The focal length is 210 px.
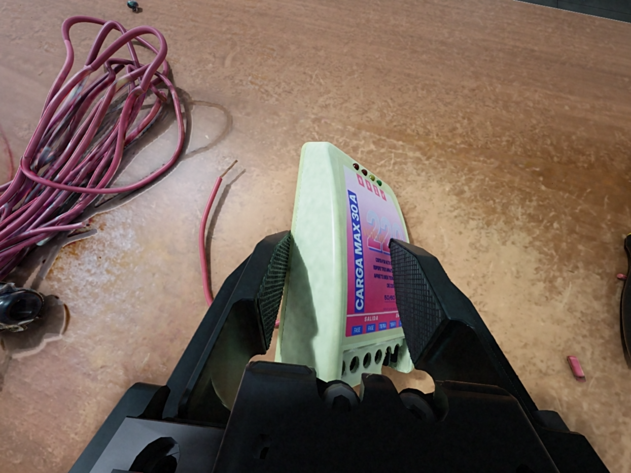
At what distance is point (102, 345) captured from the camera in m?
0.141

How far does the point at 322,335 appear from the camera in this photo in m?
0.076

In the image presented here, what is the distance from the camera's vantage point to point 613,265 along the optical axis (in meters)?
0.151

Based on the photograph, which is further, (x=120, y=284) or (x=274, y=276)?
(x=120, y=284)

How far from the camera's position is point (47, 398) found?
0.135m

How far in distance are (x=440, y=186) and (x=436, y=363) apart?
138 millimetres

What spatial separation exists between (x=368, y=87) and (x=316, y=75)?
0.046 m

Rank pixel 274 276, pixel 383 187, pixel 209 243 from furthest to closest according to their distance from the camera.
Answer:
pixel 209 243 → pixel 383 187 → pixel 274 276

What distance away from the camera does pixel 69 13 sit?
0.196 metres

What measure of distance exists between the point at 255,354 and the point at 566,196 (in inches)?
9.44

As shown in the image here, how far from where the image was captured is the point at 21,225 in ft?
0.455

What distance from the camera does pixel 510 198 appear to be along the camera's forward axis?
0.526ft

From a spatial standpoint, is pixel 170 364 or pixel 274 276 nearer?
pixel 274 276

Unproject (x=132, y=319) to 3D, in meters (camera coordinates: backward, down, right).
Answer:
(-0.144, 0.056, -0.125)

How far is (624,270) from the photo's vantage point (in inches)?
5.90

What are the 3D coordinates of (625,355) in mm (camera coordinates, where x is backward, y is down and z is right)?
(-139, 79, 205)

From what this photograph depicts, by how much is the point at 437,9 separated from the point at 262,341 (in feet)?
1.002
